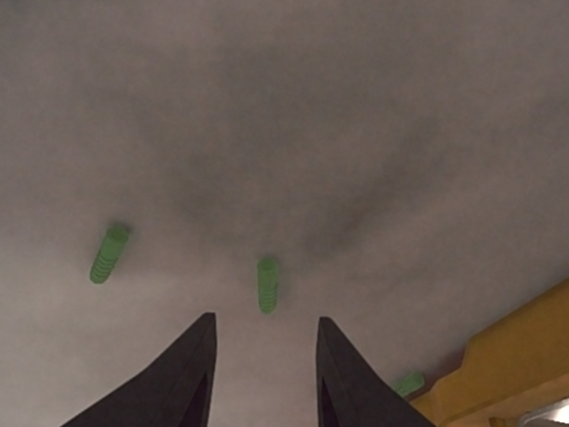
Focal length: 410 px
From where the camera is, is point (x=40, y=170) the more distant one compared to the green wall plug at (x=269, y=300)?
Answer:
No.
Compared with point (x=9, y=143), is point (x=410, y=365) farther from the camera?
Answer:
Yes.
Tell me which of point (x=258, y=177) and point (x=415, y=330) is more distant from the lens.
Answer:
Point (x=415, y=330).
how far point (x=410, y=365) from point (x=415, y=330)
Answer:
3.2 centimetres.
